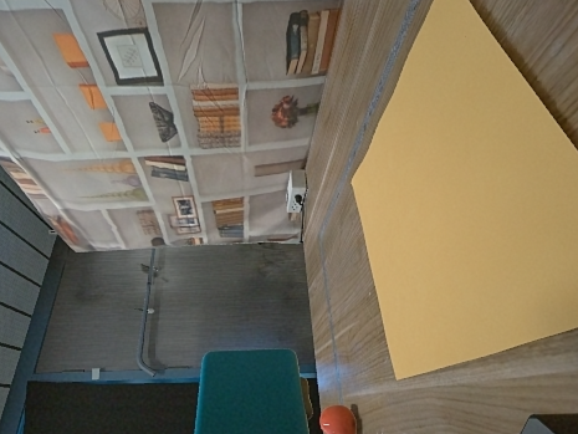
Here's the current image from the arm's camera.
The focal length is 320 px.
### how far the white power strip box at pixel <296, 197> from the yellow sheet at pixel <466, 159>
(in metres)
0.714 m.

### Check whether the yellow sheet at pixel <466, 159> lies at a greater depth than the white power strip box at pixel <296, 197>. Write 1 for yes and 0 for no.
0

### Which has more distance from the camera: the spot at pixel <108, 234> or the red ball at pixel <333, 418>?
The spot at pixel <108, 234>.

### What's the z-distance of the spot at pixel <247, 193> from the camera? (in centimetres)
105.7 cm.

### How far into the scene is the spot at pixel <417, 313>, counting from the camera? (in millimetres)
352 mm.

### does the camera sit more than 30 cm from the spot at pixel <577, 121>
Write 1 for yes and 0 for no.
0

